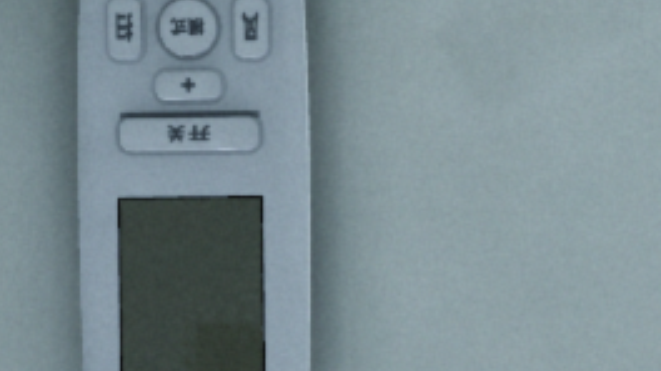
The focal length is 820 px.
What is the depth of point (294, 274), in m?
0.170
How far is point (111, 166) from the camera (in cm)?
17.0
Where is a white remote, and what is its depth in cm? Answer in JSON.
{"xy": [153, 324], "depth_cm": 17.0}
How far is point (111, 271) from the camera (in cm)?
17.0
